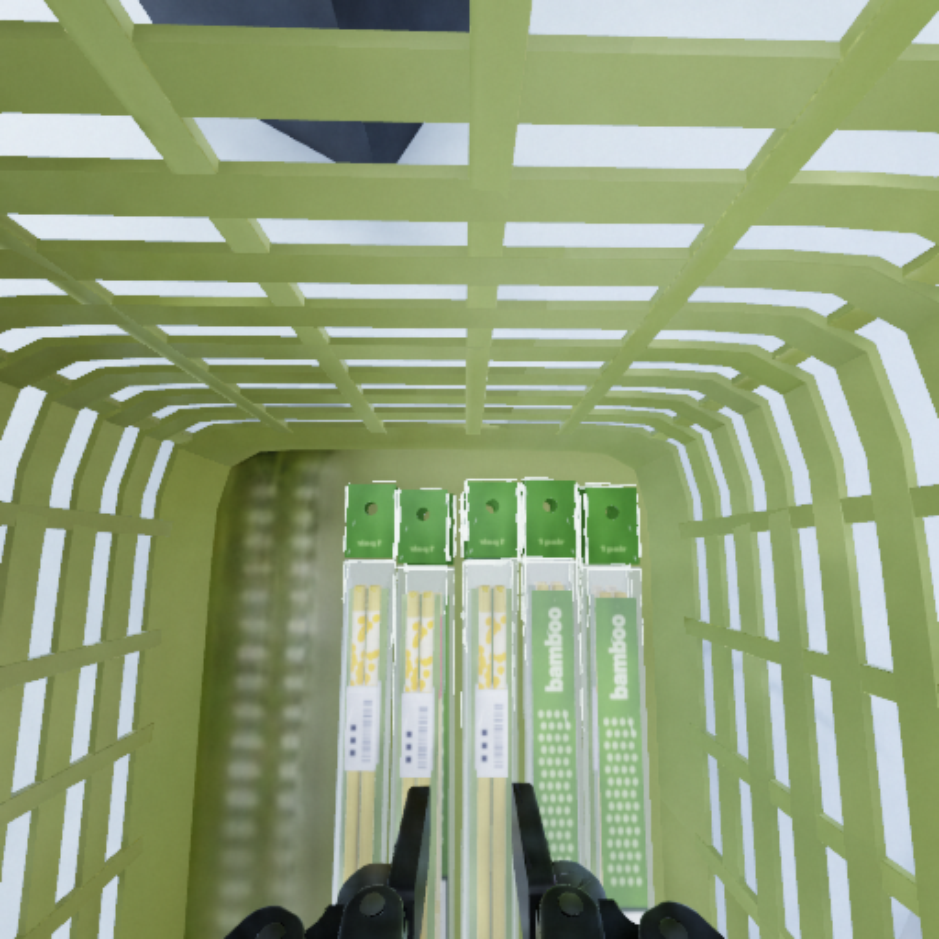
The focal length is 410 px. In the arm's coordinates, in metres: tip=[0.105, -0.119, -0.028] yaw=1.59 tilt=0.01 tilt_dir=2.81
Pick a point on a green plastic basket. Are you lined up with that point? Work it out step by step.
Green plastic basket: at (180, 868)
Where the gripper would land: (470, 722)
Offset right in the image ≈ -0.133 m
Offset up in the image ≈ -0.069 m
Image right, in the arm's axes = (cos(yaw), sin(yaw)) = (cos(1.59), sin(1.59)) = (-0.019, 1.000)
Image up, in the arm's axes = (-sin(yaw), cos(yaw)) = (-1.000, -0.019)
Move = offset right × image right + offset up × image up = -0.133 × (-0.019, 1.000) + (-0.069) × (-1.000, -0.019) = (0.072, -0.132) m
Target = tip + move = (0.105, -0.119) + (0.072, -0.132) = (0.177, -0.251) m
Length of the move = √(0.072² + (-0.132)²) = 0.150 m
Lined up (within 0.02 m)? 0.150 ≥ 0.02, so no
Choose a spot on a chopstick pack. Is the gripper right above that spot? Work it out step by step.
Chopstick pack: at (496, 587)
Where the gripper would land: (470, 722)
Offset right in the image ≈ 0.011 m
Offset up in the image ≈ 0.060 m
Image right, in the arm's axes = (cos(yaw), sin(yaw)) = (cos(1.59), sin(1.59)) = (-0.019, 1.000)
Image up, in the arm's axes = (-sin(yaw), cos(yaw)) = (-1.000, -0.019)
Move = offset right × image right + offset up × image up = 0.011 × (-0.019, 1.000) + 0.060 × (-1.000, -0.019) = (-0.060, 0.010) m
Target = tip + move = (0.105, -0.119) + (-0.060, 0.010) = (0.045, -0.109) m
Length of the move = √((-0.060)² + 0.010²) = 0.061 m
Lined up (within 0.02 m)? 0.061 ≥ 0.02, so no
